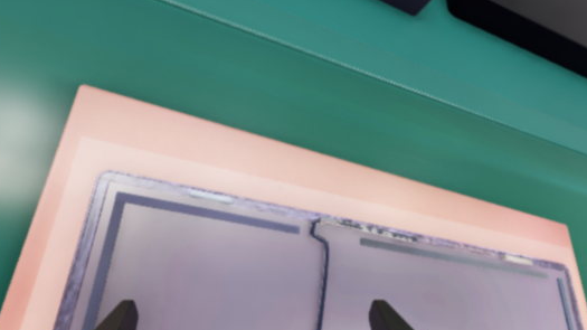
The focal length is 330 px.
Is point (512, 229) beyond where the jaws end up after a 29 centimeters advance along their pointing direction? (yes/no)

no

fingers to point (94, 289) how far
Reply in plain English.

Point (94, 289) is 8.0 centimeters away.

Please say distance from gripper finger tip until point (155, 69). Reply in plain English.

The fingertips are 17.8 centimeters from point (155, 69).

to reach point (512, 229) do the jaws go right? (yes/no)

yes

